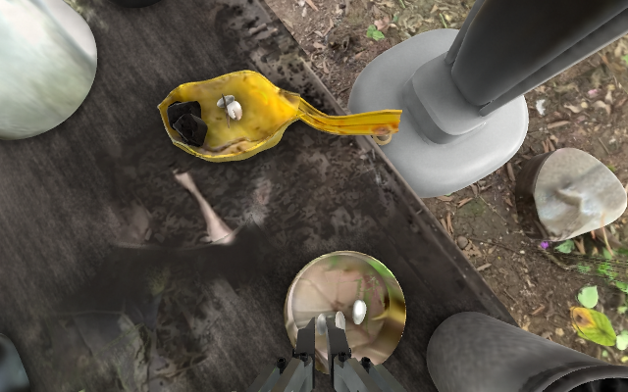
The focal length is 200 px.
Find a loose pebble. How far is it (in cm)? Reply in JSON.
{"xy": [360, 315], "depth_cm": 19.3}
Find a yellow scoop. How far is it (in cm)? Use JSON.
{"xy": [259, 94], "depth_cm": 21.9}
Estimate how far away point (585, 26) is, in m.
0.258
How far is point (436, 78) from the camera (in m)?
0.582
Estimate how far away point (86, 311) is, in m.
0.210
